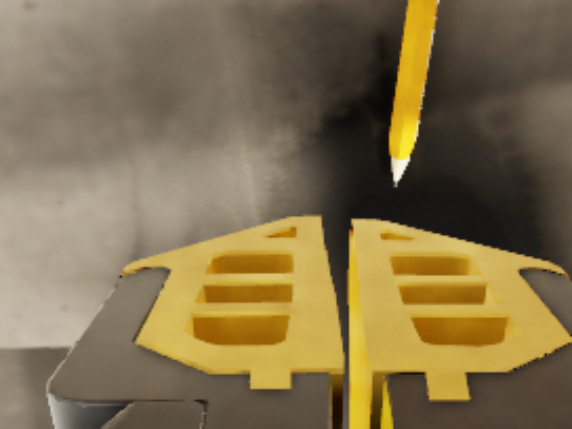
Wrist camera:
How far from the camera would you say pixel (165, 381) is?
Roughly 3.4 in
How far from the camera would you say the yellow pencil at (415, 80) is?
Roughly 9.6 in
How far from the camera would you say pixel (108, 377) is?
Roughly 3.5 in
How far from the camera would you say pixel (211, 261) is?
Roughly 4.9 in
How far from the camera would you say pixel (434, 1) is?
Roughly 9.1 in
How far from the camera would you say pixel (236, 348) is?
Roughly 3.7 in
